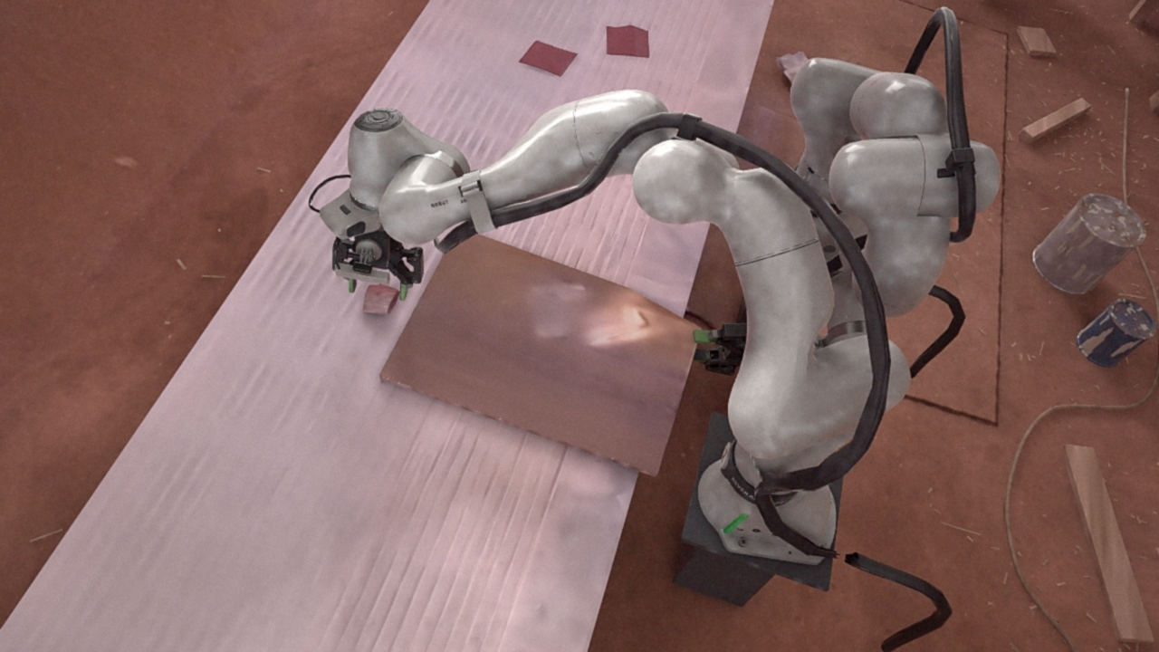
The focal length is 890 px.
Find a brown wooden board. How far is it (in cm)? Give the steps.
Pixel: (496, 359)
Endpoints: (417, 302), (681, 396)
Apparent span = sqrt((681 - 417)**2 + (396 - 302)**2) = 280 px
Real span ~ 48.4 cm
Distance from the camera = focal length * real span / apparent span = 890 * 48.4 / 280 = 153.8 cm
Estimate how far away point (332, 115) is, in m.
2.218
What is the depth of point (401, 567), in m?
1.294
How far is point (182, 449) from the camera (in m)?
1.342
